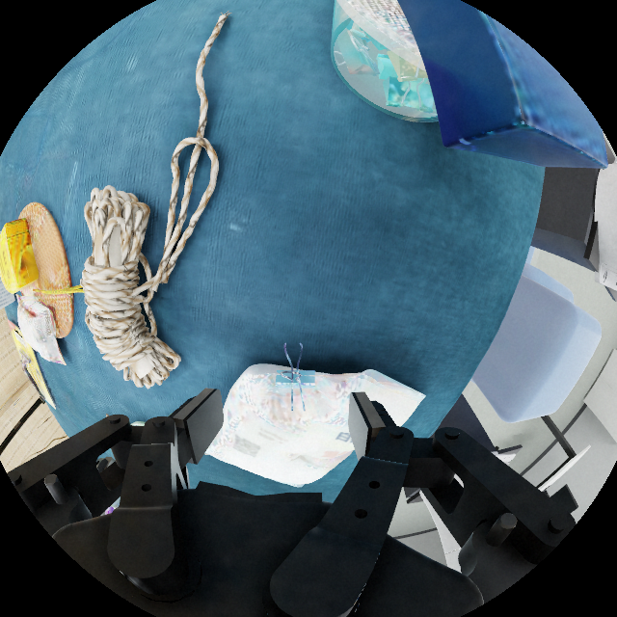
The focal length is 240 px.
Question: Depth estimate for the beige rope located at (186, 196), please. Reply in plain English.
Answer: Maybe 121 mm.

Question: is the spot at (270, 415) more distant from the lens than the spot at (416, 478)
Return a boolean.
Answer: true

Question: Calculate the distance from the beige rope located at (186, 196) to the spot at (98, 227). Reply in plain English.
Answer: Around 61 mm.

